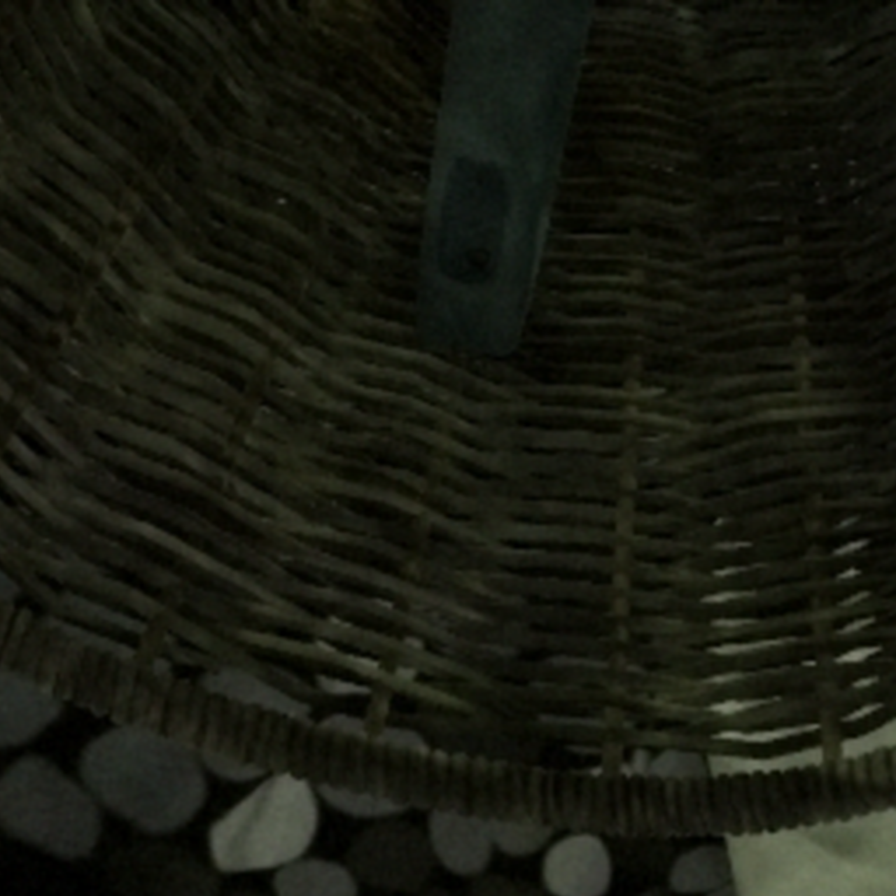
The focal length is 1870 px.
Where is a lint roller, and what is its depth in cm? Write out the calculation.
Pixel: (484, 103)
Endpoints: (434, 156), (555, 181)
Size in pixels = sqrt((555 - 434)^2 + (181 - 156)^2) = 124 px
Actual size: about 2.1 cm
Depth = focal length * actual size / size in pixels = 1870 * 2.1 / 124 = 31.7 cm
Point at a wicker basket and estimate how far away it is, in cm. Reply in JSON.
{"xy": [785, 456], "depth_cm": 32.1}
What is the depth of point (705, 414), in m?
0.335
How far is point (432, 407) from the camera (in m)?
0.330
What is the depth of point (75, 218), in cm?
30.8
